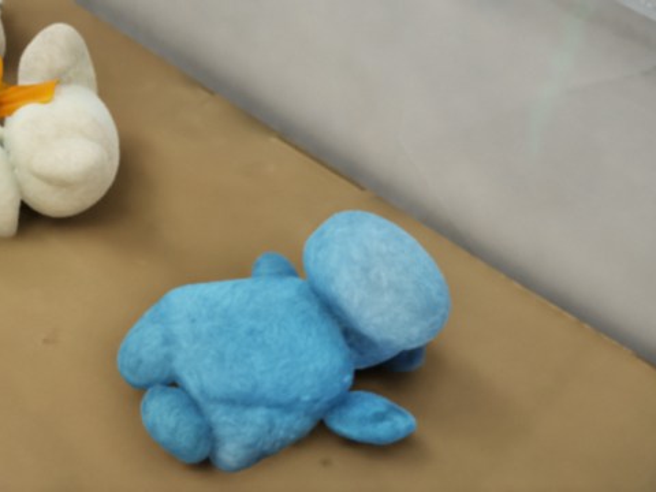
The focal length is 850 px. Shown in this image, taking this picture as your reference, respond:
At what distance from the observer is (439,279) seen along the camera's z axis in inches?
6.68

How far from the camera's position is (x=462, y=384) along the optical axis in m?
0.20

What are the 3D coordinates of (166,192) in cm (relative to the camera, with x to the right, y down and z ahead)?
(-4.5, -1.5, 23.4)

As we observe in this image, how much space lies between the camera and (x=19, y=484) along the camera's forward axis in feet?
0.53

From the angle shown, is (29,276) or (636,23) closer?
(636,23)

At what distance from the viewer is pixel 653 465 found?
0.19 m

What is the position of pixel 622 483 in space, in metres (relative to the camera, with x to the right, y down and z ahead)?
(0.064, 0.052, 0.186)

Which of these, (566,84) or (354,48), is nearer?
(566,84)

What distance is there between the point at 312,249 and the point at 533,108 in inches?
2.66

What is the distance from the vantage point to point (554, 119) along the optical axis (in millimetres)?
199

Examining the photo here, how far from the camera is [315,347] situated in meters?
0.17

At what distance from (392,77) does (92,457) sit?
0.12 meters

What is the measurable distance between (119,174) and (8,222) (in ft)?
0.12

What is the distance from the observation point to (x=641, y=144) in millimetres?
187

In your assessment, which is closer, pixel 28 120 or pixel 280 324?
pixel 280 324

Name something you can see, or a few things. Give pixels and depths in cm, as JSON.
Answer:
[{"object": "blue doll", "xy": [283, 327], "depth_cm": 17.1}]

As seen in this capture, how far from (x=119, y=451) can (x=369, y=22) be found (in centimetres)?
12.4

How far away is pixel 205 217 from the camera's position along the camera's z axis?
22.9 cm
